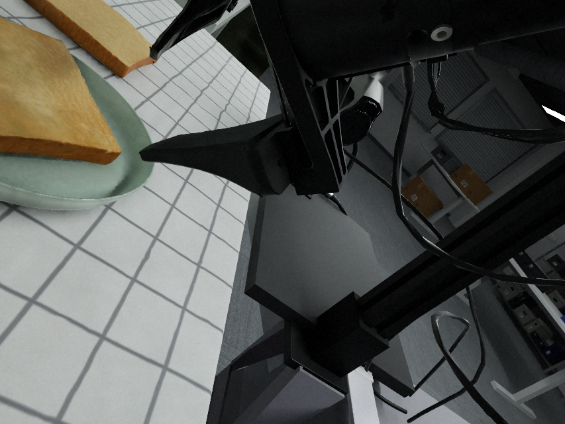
> Is point (97, 254) more than 0.1 metres from where the picture was taken?
(A) Yes (B) No
A
> Q: distance between point (552, 161) and point (28, 205)?
(A) 0.118 metres (B) 0.354 metres (C) 0.204 metres (D) 0.068 metres
B
> Depth estimate for point (438, 6), please.
(A) 0.101 metres (B) 0.017 metres (C) 0.030 metres (D) 0.055 metres
A
> Which would the camera see as farther away: point (11, 397) or point (310, 71)?
(A) point (310, 71) (B) point (11, 397)
B
> Depth to point (28, 205), please.
(A) 0.130 metres (B) 0.231 metres
B
